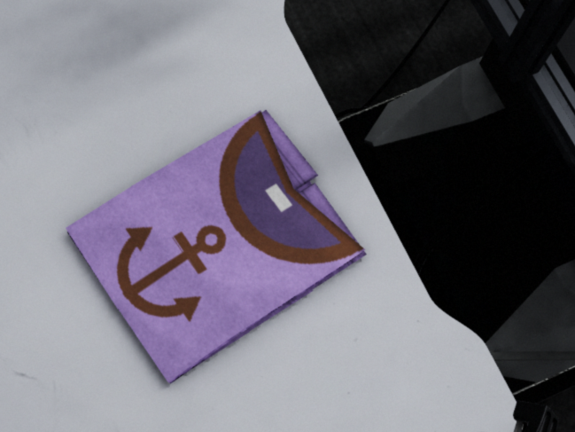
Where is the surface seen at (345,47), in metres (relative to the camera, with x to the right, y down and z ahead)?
(0.105, -0.308, 1.748)

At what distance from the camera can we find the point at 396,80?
173.2cm

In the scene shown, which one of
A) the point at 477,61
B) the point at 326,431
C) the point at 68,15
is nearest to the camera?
the point at 326,431

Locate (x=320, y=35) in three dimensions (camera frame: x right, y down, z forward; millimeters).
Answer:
(60, -332, 1753)

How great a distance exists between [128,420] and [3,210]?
0.219 m

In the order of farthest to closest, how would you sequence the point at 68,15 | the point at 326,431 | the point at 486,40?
1. the point at 486,40
2. the point at 68,15
3. the point at 326,431

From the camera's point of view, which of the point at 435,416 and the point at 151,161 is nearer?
the point at 435,416

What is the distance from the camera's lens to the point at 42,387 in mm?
793

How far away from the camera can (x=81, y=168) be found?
86.3cm

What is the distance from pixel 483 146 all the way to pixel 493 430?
654mm

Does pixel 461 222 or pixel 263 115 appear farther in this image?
pixel 461 222

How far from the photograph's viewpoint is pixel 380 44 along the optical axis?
5.758ft

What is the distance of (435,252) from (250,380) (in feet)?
2.175

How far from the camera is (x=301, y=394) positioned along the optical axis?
2.651 ft

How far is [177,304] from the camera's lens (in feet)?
2.644

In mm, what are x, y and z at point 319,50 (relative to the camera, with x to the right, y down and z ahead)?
(58, -302, 1742)

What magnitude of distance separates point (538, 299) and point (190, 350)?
2.292 feet

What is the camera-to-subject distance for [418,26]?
177.5cm

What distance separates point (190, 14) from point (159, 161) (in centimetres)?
15.8

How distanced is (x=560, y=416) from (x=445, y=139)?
495 mm

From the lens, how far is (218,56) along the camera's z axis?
0.913 meters

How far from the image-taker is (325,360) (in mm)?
819
